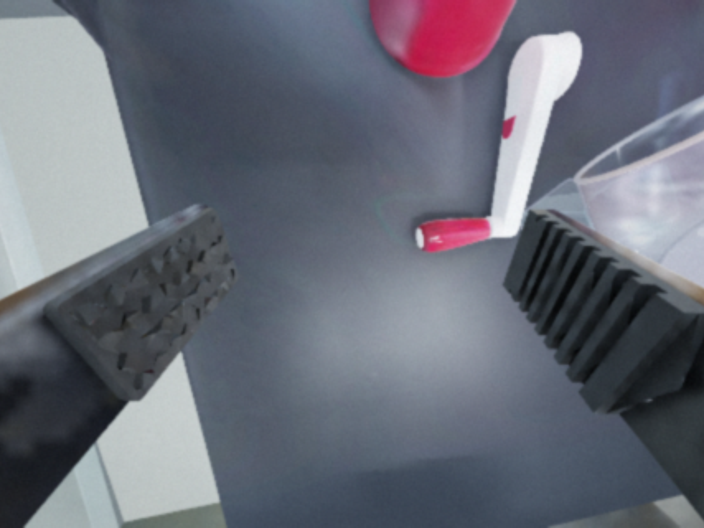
pixel [421, 30] distance from viewpoint (m): 0.168
depth at pixel [17, 480] (m): 0.035
pixel [465, 38] distance from pixel [421, 30] (m): 0.033
3D distance between pixel [388, 27] and pixel [594, 400] (m): 0.245
how much farther pixel [465, 38] is than pixel [594, 400] (m): 0.129
pixel [520, 170] depth from viewpoint (m): 0.187
